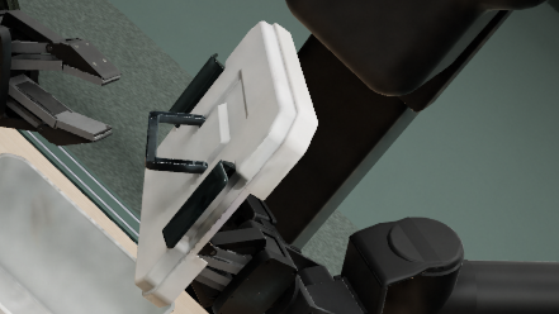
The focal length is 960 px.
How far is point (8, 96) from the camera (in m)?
0.798
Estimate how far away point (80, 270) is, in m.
0.997
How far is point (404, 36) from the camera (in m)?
0.912
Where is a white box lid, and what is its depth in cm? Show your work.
Location: (255, 104)
Edges: (139, 232), (296, 55)
Size in the image = √((296 - 139)² + (232 - 55)²) = 237 px
Actual size ≈ 18.5 cm
Distance = focal length × actual size / size in the image = 960 × 18.5 / 237 = 74.9 cm
